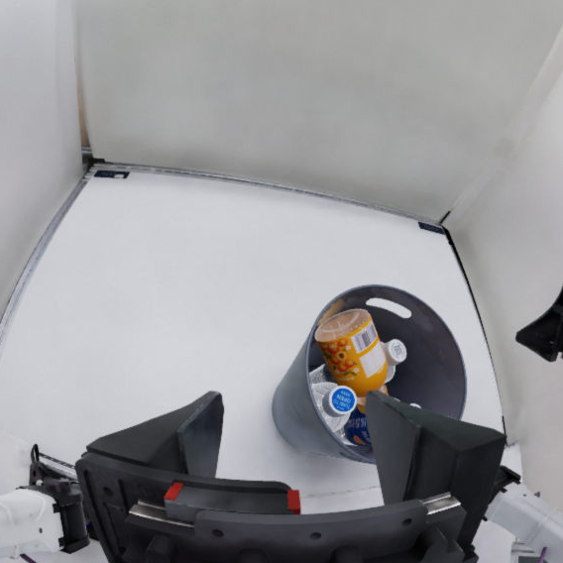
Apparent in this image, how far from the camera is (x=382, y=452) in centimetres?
10.7

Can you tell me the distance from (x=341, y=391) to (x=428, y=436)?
19.4 centimetres

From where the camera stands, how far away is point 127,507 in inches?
2.07

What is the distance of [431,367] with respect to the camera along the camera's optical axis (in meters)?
0.32

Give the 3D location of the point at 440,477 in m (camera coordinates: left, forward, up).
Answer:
(-0.050, 0.065, -0.062)

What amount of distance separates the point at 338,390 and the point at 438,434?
197mm

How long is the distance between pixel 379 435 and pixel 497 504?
1.234ft

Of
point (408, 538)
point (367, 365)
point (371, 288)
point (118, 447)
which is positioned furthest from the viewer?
point (371, 288)

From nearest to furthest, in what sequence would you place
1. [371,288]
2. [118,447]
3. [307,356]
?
[118,447] < [307,356] < [371,288]

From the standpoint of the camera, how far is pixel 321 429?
22.1 cm

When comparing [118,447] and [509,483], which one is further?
[509,483]

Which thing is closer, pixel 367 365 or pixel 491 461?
pixel 491 461

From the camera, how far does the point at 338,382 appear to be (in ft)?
0.96

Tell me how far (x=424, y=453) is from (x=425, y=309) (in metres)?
0.26

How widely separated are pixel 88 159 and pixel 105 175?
0.749ft

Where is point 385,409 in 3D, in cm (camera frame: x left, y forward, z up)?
(-4.5, 11.1, -5.7)

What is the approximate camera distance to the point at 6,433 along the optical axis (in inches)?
10.64

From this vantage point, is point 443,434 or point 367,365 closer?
point 443,434

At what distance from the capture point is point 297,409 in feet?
0.88

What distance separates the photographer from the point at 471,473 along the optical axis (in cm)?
5.9

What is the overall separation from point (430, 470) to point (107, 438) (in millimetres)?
104

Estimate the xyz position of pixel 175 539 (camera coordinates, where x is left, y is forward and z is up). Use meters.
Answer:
(0.023, 0.041, -0.057)

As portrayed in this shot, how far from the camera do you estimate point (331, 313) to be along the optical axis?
1.030 feet
